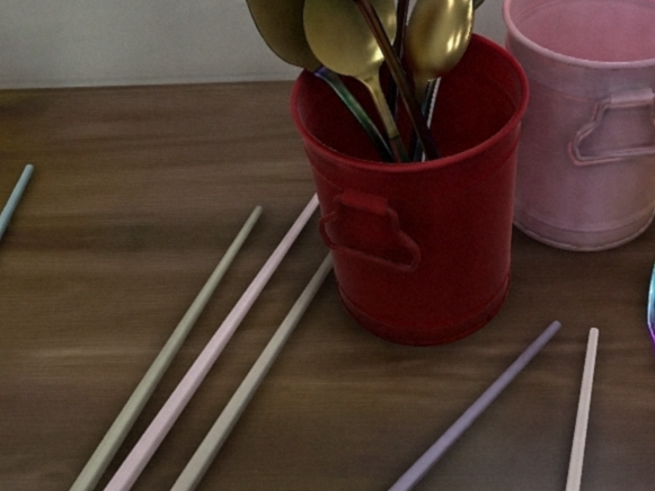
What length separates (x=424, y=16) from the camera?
270 millimetres

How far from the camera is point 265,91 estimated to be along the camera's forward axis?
457mm

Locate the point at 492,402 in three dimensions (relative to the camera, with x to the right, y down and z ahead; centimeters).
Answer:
(7.3, 6.9, 28.4)

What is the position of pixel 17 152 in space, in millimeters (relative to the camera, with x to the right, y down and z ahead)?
(-193, -58, 444)

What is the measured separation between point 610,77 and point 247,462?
0.22 meters

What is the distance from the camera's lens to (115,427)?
295 millimetres

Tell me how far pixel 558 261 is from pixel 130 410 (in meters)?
0.22

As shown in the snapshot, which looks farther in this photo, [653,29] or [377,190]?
[653,29]

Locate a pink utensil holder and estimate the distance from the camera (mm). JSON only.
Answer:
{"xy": [627, 18], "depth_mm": 321}

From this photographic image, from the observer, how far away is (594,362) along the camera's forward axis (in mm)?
286

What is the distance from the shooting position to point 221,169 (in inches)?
16.14

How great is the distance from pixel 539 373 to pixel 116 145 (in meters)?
0.30

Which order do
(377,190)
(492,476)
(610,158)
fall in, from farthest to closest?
(610,158) → (492,476) → (377,190)

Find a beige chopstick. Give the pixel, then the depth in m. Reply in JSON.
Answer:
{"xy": [191, 482], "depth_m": 0.273}

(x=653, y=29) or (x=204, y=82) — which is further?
(x=204, y=82)

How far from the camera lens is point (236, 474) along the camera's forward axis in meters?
0.28

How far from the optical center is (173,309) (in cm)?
34.3

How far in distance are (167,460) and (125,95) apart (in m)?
0.28

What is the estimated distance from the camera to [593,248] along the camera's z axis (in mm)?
329

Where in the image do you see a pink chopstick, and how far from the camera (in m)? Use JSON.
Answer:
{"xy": [162, 423], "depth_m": 0.293}
